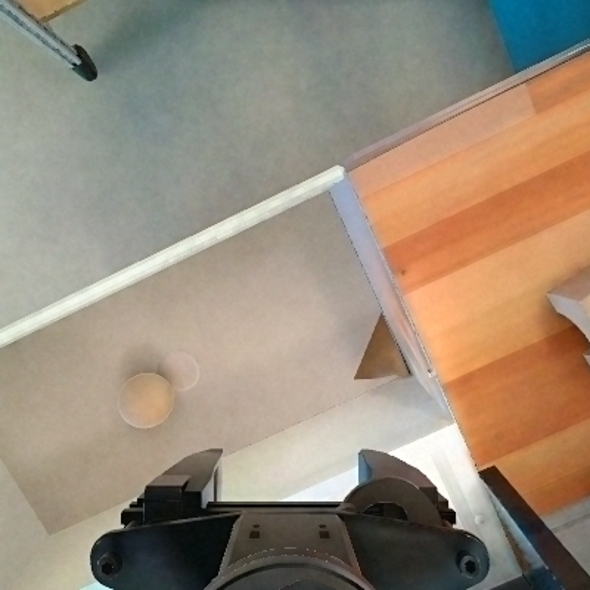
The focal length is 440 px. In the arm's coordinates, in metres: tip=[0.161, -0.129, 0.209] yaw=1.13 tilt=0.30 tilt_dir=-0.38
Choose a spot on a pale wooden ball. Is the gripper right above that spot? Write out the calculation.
Pale wooden ball: at (146, 397)
Going straight down, the gripper lands at: (284, 354)
Offset right in the picture ≈ -0.100 m
Offset up in the picture ≈ -0.020 m
Picture right, in the arm's axes = (cos(yaw), sin(yaw)) = (cos(1.13), sin(1.13)) = (0.427, 0.904)
Picture up, in the arm's axes = (-sin(yaw), cos(yaw)) = (-0.904, 0.427)
Move = offset right × picture right + offset up × picture up = -0.100 × (0.427, 0.904) + (-0.020) × (-0.904, 0.427) = (-0.025, -0.099) m
Target = tip + move = (0.161, -0.129) + (-0.025, -0.099) = (0.136, -0.228) m
Distance to move = √((-0.025)² + (-0.099)²) = 0.102 m
Lined up (within 0.02 m)? 0.102 ≥ 0.02, so no
